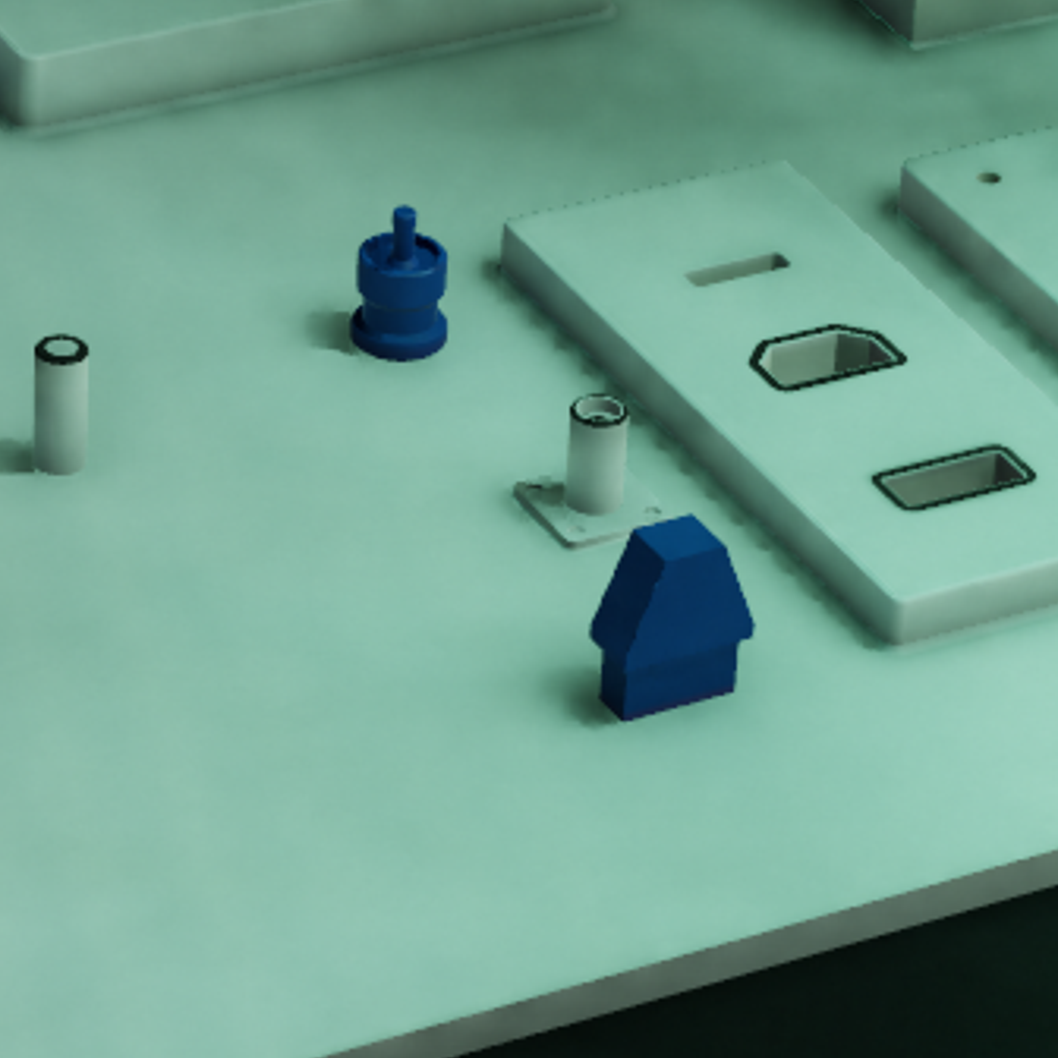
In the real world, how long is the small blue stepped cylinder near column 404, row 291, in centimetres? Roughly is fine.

2 cm

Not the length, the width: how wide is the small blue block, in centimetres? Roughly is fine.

2 cm

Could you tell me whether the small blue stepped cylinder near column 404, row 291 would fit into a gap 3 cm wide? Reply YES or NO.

YES

